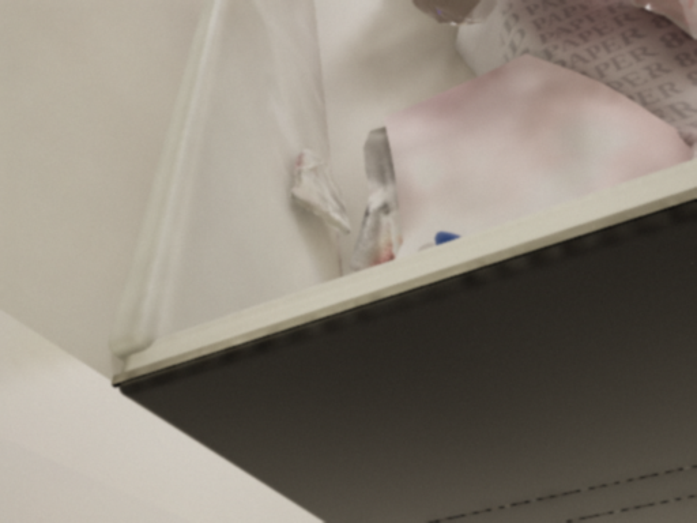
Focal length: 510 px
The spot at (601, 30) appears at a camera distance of 31.3 cm.
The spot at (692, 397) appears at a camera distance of 15.0 cm.
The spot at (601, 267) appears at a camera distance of 10.3 cm.
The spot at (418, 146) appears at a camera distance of 29.2 cm.
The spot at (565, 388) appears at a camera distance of 14.0 cm.
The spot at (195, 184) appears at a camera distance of 17.6 cm.
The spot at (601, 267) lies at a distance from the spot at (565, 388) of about 5.0 cm.
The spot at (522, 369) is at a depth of 13.0 cm.
